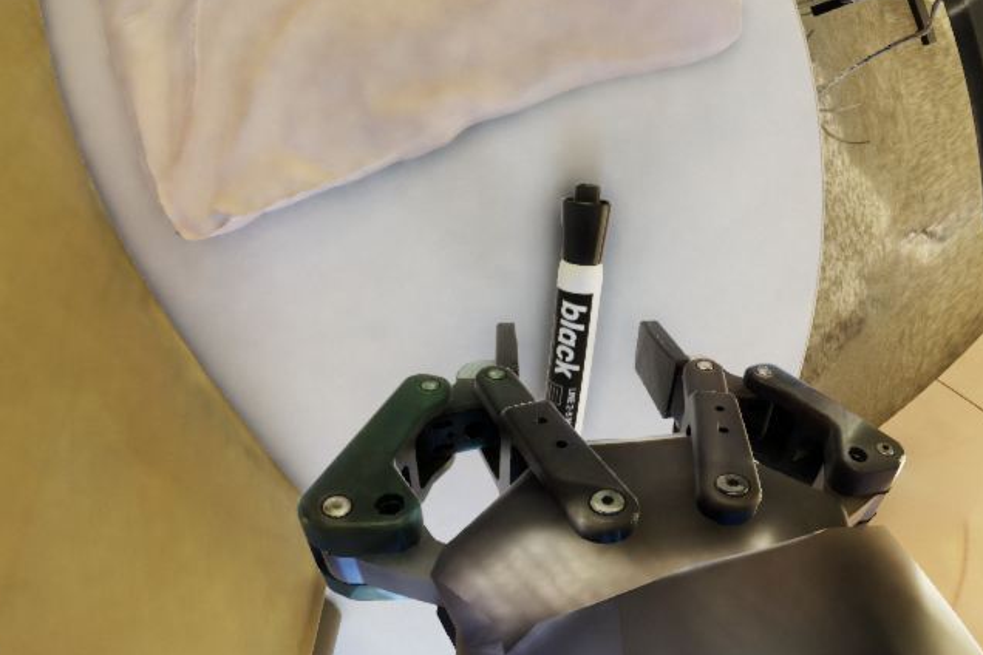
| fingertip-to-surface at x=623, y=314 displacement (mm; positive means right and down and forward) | 24, -4, 18 |
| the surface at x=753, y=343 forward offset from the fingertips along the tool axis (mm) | 19 |
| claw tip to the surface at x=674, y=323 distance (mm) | 53 |
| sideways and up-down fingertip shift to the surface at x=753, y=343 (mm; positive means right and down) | 97, 15 |
